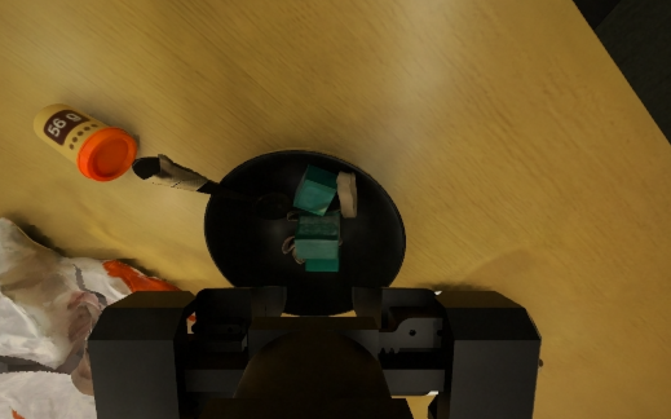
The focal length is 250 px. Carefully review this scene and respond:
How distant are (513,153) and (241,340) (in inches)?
10.45

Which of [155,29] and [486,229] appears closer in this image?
[155,29]

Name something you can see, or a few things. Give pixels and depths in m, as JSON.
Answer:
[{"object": "spoon", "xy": [264, 206], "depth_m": 0.243}, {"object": "teal block", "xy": [308, 193], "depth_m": 0.226}, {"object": "play dough tub", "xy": [65, 127], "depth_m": 0.199}, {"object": "rubber band", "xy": [349, 198], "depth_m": 0.236}]

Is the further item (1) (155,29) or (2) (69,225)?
(2) (69,225)

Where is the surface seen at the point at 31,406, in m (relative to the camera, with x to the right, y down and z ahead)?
(-0.363, 0.237, 0.267)

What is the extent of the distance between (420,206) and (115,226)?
1.153ft

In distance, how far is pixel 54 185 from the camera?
264mm

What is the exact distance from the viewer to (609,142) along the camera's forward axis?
0.23 metres

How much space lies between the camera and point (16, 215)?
283 mm

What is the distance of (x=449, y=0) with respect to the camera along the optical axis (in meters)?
0.19

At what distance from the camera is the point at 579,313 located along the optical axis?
32.8 centimetres

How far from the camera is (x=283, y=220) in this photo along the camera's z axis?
27.0cm

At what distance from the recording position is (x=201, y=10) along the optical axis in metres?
0.20

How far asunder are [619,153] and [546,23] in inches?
5.34

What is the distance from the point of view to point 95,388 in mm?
91

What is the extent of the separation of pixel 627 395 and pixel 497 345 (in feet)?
1.86

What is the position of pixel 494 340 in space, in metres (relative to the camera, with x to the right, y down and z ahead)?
(0.061, 0.052, 0.097)

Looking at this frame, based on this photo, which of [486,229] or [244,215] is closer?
[244,215]
